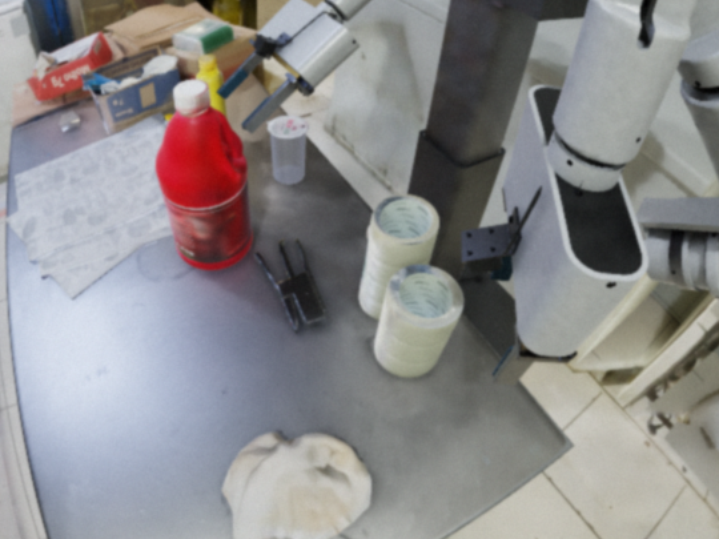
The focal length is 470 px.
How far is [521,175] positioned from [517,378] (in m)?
0.163

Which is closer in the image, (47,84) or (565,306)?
(565,306)

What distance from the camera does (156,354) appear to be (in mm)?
642

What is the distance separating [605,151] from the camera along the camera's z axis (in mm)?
209

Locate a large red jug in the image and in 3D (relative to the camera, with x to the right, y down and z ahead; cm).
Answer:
(197, 147), at (-20.8, -15.5, 56.9)

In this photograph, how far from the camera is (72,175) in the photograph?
2.817ft

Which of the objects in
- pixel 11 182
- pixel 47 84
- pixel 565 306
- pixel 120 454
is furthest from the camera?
pixel 47 84

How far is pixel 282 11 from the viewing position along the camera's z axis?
0.628 meters

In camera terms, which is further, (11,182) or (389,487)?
(11,182)

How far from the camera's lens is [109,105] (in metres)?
0.909

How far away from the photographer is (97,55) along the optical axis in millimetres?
990

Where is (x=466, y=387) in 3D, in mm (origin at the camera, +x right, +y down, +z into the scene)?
(153, 171, 655)

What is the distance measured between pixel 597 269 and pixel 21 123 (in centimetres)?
129.1

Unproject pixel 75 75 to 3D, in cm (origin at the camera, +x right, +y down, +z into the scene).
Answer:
(-72.5, -47.9, 97.9)

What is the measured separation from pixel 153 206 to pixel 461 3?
0.658 meters

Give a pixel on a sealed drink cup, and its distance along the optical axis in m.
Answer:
[284, 167], 0.858 m

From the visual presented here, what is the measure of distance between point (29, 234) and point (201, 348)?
435 mm

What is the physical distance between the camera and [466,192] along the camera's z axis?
0.943 metres

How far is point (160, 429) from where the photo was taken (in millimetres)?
573
